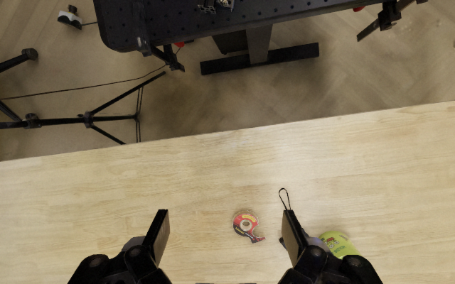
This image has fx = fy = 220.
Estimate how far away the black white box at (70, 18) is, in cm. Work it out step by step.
Actual span ≈ 10.8 cm
Edge pixels: (68, 26), (75, 6)
Span in pixels = sqrt((75 - 68)^2 + (26 - 6)^2) = 21 px
Depth = focal length * actual span / span in pixels = 220 * 10.8 / 21 = 113.1 cm
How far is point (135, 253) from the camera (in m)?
0.121
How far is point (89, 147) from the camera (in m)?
1.319
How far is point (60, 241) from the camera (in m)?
0.624
